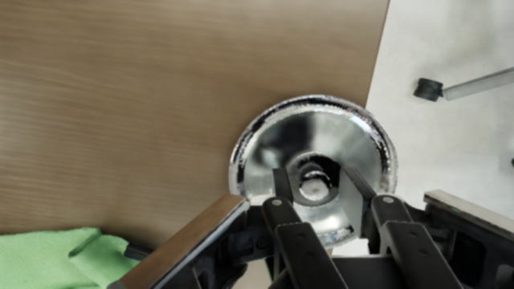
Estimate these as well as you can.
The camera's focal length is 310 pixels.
Looking at the wrist camera feed, what's the up/down separation between pixel (x=116, y=134) and the gripper's pointing line, in m? Digits only. Positive means up.
Answer:
0.024
Pixel (x=116, y=134), left of the hand or right of it?
Answer:
left
Looking at this frame, how far are the fingertips from pixel (x=294, y=164), in m? Digits only.
Answer:
0.014
How far must the jaws travel forward to reach the level of pixel (x=42, y=248), in m? Digits only.
Answer:
0.012
